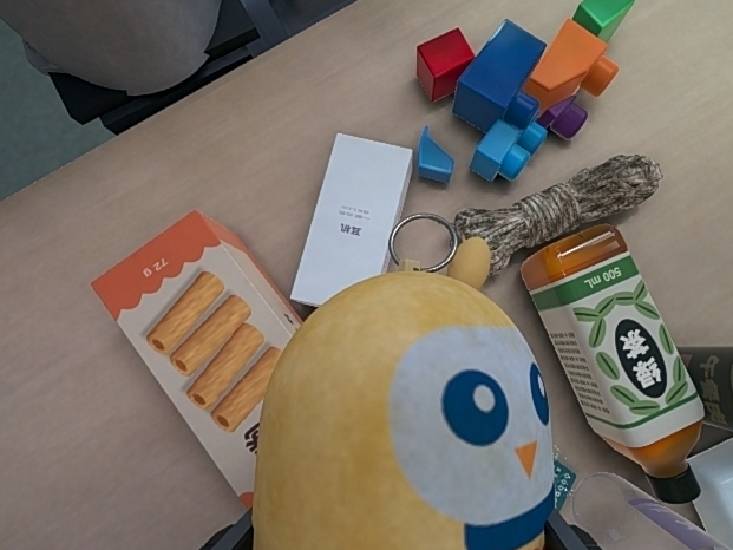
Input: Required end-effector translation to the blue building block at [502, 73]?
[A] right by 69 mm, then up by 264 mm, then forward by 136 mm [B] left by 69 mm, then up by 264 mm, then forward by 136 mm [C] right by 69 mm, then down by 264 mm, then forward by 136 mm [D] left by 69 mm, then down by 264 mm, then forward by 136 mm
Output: A
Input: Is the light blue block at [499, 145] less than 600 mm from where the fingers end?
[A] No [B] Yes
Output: B
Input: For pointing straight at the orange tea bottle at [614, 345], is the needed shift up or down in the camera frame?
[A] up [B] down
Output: A
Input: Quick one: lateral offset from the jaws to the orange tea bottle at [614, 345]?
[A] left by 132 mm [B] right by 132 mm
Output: B
